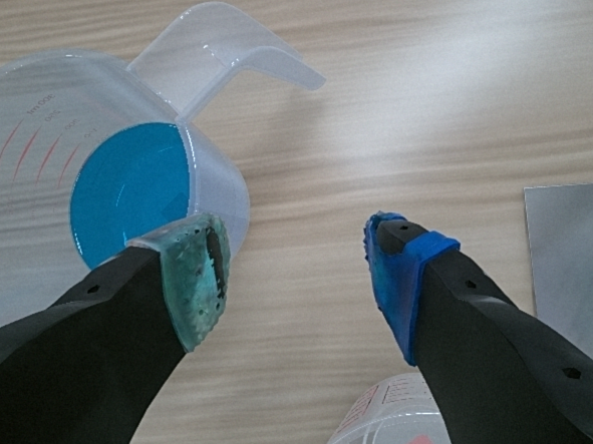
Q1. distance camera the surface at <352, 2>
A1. 229mm

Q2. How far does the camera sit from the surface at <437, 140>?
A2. 216mm

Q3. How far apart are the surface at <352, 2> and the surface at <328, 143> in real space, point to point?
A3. 73mm

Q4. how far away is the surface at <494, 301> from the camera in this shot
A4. 72mm

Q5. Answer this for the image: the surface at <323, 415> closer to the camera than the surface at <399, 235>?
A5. no

